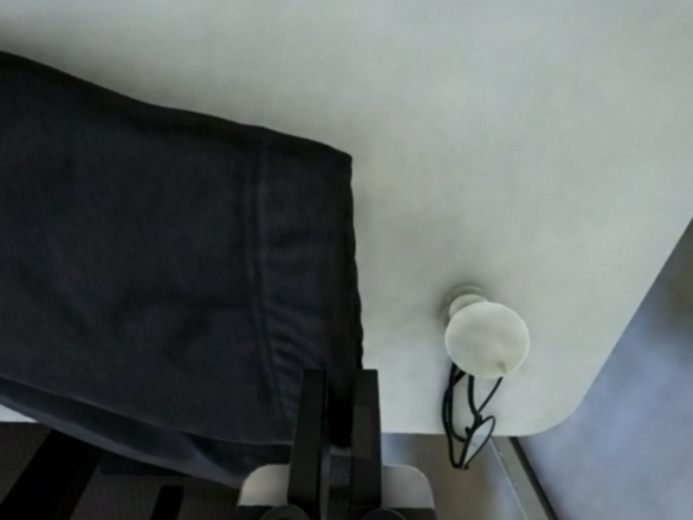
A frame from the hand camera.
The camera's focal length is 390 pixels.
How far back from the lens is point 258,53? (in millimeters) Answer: Approximately 190 mm.
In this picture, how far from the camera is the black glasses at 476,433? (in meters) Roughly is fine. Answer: About 0.32 m from the camera.
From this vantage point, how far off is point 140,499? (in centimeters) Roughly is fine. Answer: Depth: 159 cm.
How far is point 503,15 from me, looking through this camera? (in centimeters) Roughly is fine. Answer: Roughly 19 cm from the viewpoint.
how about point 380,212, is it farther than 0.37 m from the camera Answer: No.
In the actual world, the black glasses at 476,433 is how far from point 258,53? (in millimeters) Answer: ~310 mm
